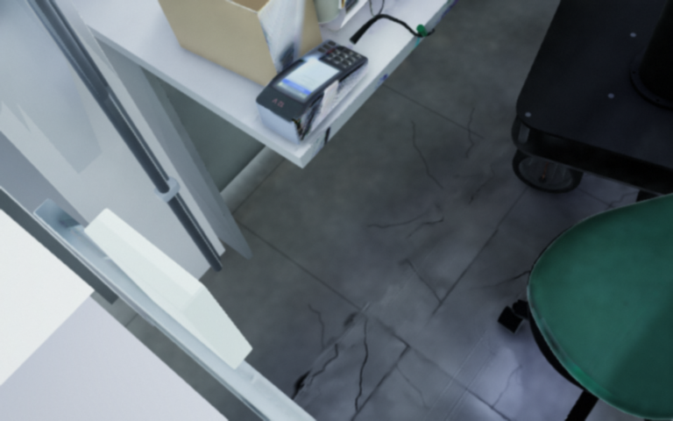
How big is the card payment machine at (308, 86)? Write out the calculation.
True size: about 16.6 cm
Endpoints: (270, 128), (346, 47)
Size in the image = sqrt((346 - 270)^2 + (128 - 47)^2) = 111 px
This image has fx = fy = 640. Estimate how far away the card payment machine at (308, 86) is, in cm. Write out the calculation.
Distance from the camera = focal length * true size / size in the image = 640 * 16.6 / 111 = 95.7 cm
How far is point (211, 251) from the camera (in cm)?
168.6
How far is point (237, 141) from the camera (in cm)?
182.8
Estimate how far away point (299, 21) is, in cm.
89.2
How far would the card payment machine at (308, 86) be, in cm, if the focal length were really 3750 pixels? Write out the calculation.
Distance from the camera = focal length * true size / size in the image = 3750 * 16.6 / 111 = 560.8 cm
